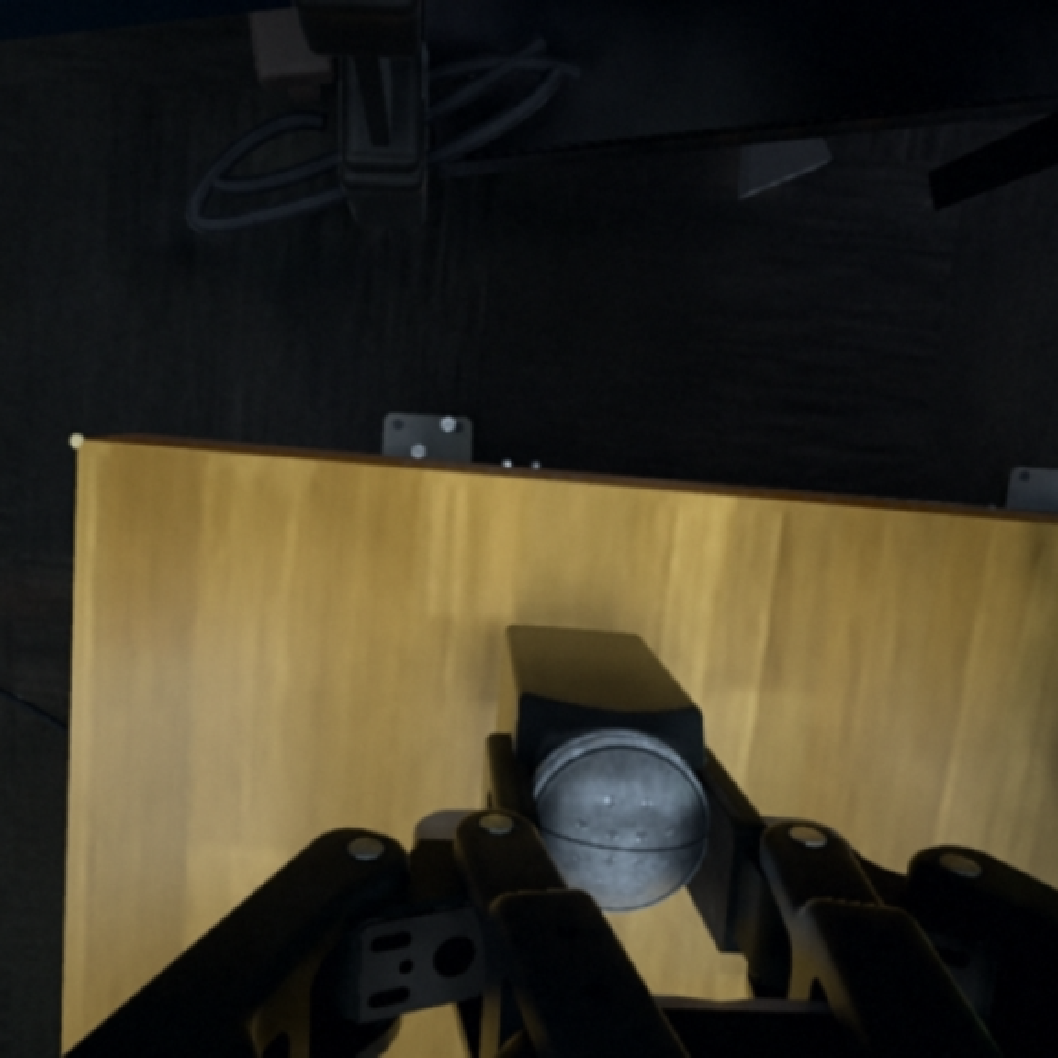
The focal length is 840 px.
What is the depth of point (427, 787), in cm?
22.2
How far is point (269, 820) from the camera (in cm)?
22.3
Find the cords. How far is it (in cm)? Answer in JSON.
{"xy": [289, 212], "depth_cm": 26.5}
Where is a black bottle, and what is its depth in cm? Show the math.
Location: (577, 750)
Edges: (527, 768), (697, 768)
Size in pixels = 697 - 527 = 170 px
True size ≈ 2.9 cm
Distance from the camera = focal length · true size / size in pixels = 840 · 2.9 / 170 = 14.3 cm
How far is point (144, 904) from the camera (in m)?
0.23
